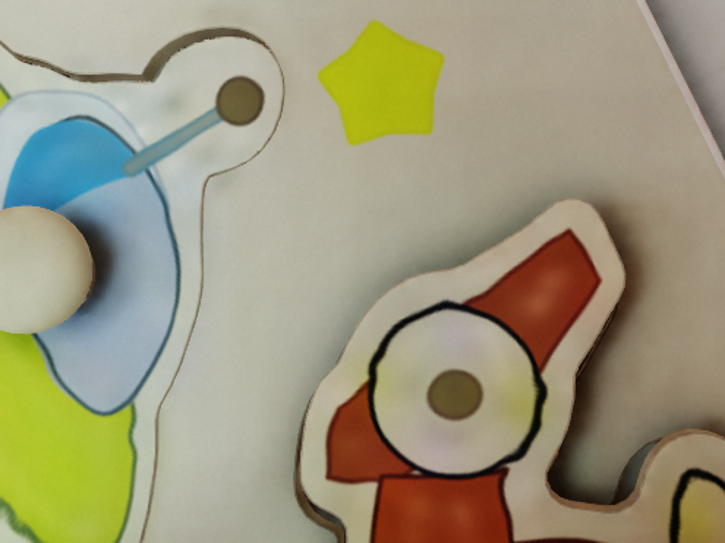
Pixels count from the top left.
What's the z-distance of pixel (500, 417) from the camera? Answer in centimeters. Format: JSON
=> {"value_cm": 9.8}
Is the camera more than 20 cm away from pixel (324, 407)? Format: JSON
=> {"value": false}
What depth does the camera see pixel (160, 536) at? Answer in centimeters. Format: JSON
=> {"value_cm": 10.9}
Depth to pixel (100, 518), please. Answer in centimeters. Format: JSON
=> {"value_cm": 10.9}
